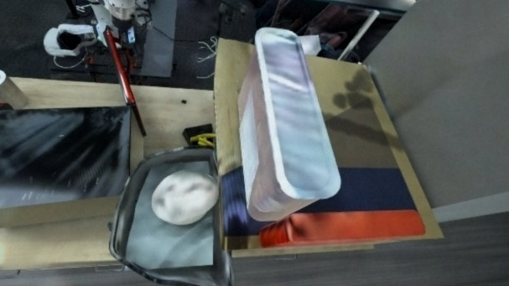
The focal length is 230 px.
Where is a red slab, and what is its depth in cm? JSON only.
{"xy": [369, 230], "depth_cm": 43.1}
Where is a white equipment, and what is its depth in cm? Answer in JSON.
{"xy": [54, 40], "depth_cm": 112.0}
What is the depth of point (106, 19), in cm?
107.8
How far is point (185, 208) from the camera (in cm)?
63.0
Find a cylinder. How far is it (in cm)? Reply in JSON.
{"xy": [0, 82], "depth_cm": 90.7}
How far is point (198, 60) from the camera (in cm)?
254.2
